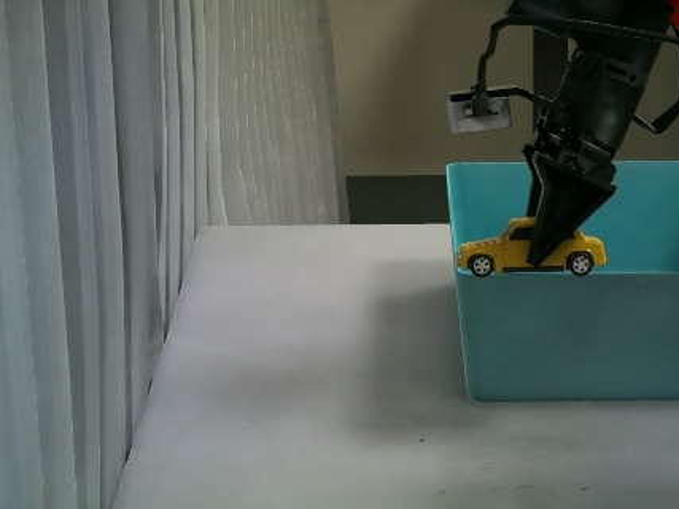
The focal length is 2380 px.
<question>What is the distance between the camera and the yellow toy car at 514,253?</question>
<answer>roughly 1.68 metres</answer>
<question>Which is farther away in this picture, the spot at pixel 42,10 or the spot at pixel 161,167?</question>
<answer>the spot at pixel 161,167</answer>
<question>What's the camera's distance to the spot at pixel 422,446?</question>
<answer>roughly 1.74 metres</answer>
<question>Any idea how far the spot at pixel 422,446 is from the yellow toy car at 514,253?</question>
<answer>roughly 0.16 metres</answer>
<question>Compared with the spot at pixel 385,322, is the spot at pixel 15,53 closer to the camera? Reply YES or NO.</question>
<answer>YES</answer>
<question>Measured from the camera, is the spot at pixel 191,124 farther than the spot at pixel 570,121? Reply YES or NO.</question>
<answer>YES</answer>
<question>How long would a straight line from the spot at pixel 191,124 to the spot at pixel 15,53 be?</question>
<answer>roughly 0.88 metres</answer>
